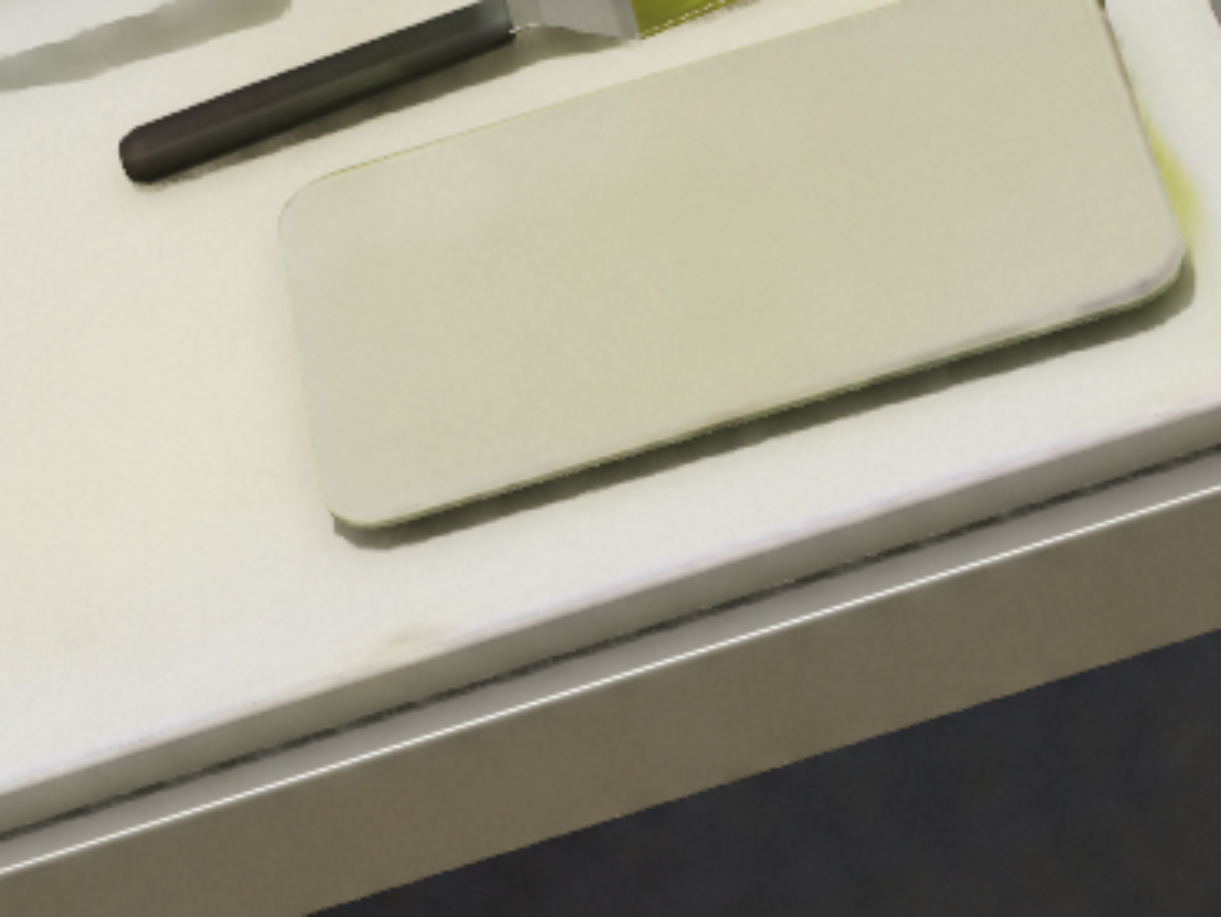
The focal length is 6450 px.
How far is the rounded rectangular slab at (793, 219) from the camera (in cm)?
148.1
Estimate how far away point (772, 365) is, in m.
1.453
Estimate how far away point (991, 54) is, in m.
1.508
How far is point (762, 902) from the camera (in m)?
1.875
